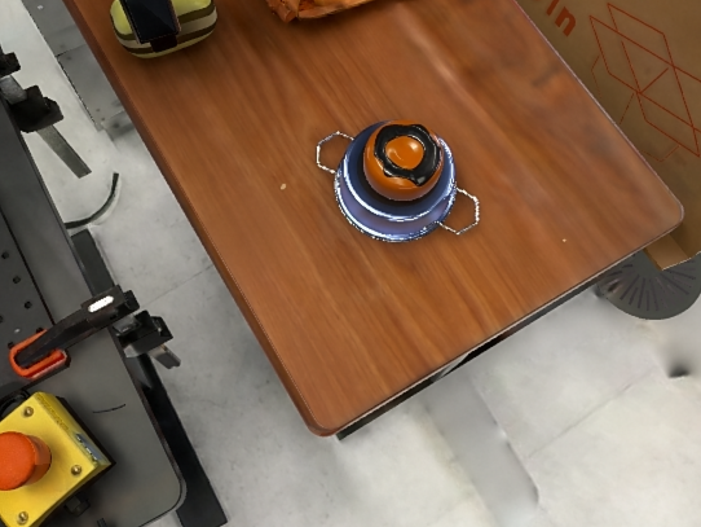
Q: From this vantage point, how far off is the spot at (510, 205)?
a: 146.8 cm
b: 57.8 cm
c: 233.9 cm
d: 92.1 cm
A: b: 57.8 cm
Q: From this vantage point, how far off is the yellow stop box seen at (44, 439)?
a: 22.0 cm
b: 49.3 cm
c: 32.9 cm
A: b: 49.3 cm
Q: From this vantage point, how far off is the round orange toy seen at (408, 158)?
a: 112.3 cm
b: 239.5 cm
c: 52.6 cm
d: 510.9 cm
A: c: 52.6 cm
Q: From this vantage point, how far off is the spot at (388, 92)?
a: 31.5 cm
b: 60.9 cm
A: b: 60.9 cm
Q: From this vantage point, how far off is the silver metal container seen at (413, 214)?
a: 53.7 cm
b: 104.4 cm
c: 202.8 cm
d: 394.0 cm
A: a: 53.7 cm
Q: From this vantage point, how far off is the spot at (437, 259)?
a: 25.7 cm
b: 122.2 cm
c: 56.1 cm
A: c: 56.1 cm
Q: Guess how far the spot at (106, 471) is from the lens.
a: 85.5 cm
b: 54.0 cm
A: b: 54.0 cm
